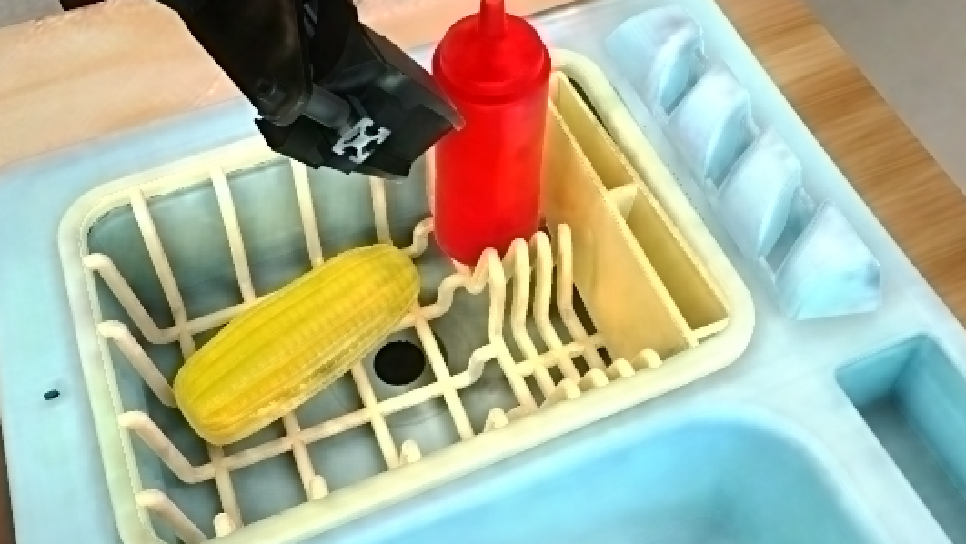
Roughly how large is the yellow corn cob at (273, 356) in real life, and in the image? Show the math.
Physical size ≈ 8.4 cm
Edge pixels: (185, 416), (413, 263)
Size in pixels = √((413 − 185)² + (416 − 263)²) = 275 px
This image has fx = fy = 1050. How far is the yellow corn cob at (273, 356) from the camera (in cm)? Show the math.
Depth = focal length × physical size / size in pixels = 1050 × 8.4 / 275 = 32.1 cm
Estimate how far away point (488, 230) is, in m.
0.339
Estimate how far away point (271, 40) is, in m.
0.209
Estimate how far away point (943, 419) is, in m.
0.316
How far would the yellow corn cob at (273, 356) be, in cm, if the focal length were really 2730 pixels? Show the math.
Depth = focal length × physical size / size in pixels = 2730 × 8.4 / 275 = 83.4 cm
